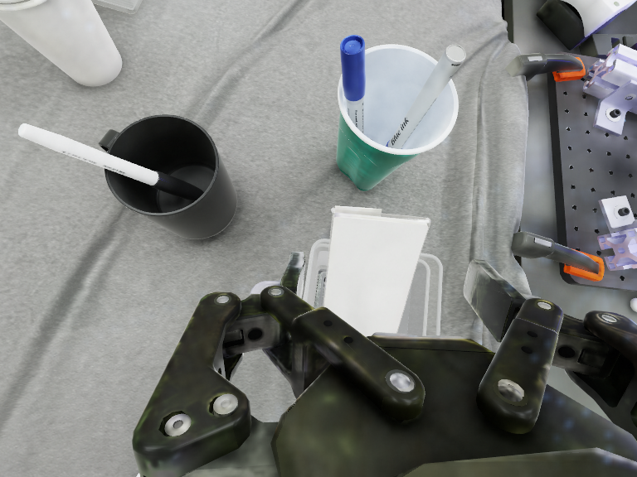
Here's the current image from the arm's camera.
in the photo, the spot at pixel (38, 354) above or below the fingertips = below
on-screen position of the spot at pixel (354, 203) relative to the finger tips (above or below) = above
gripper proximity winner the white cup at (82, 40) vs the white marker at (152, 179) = the white marker
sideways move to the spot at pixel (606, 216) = right: 11.5 inches
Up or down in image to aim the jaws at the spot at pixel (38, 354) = down
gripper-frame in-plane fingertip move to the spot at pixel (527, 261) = right: 7.9 inches, then down: 3.1 inches
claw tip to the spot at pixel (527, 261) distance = 10.8 inches
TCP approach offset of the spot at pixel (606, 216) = 7.6 inches
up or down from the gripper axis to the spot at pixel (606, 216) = down
